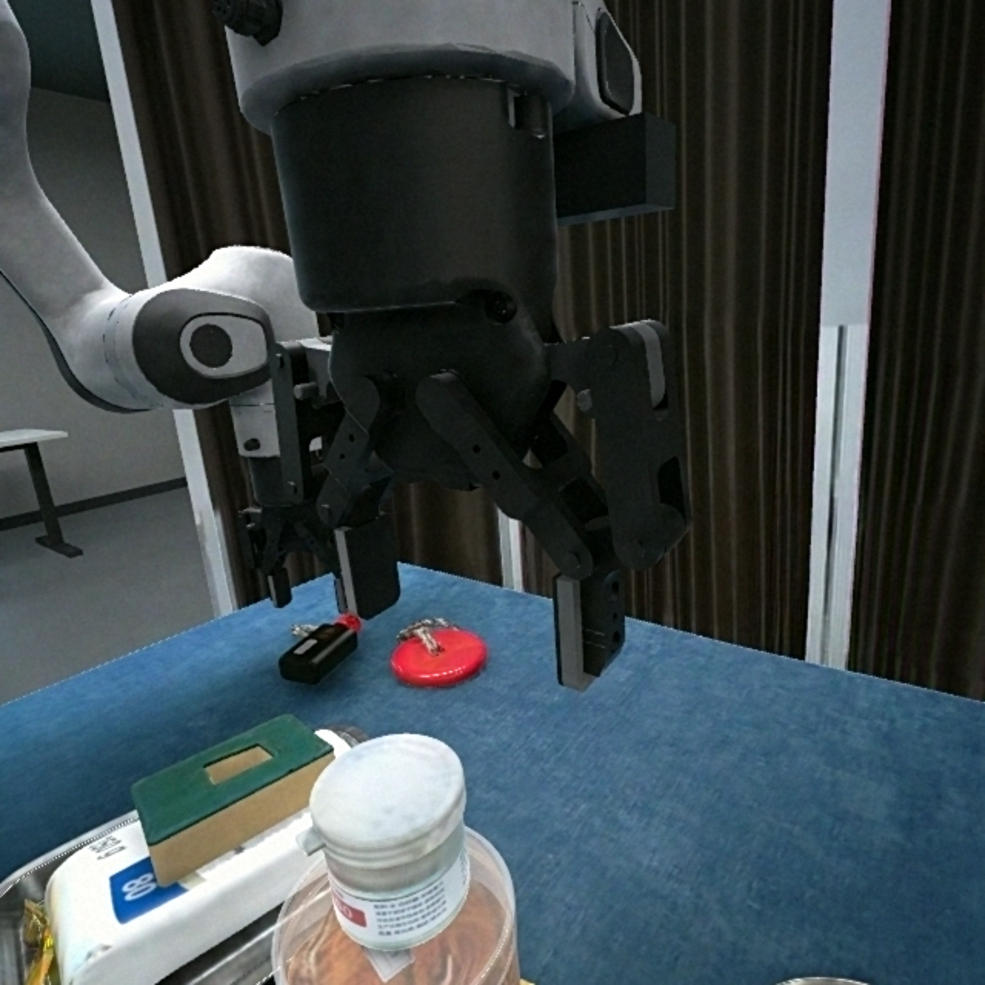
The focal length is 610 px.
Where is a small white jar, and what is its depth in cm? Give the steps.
Pixel: (397, 913)
Endpoints: (335, 910), (469, 872)
Size in pixels = sqrt((469 - 335)^2 + (910 - 872)^2) = 139 px
Real size: about 4.5 cm
Distance = focal length * real size / size in pixels = 610 * 4.5 / 139 = 19.7 cm
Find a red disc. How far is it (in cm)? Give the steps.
Pixel: (414, 651)
Endpoints: (394, 653), (485, 653)
Size in pixels = 485 - 394 = 91 px
Real size: about 9.5 cm
Distance = focal length * real size / size in pixels = 610 * 9.5 / 91 = 63.7 cm
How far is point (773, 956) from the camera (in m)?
0.315
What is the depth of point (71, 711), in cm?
59.9
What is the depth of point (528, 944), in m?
0.333
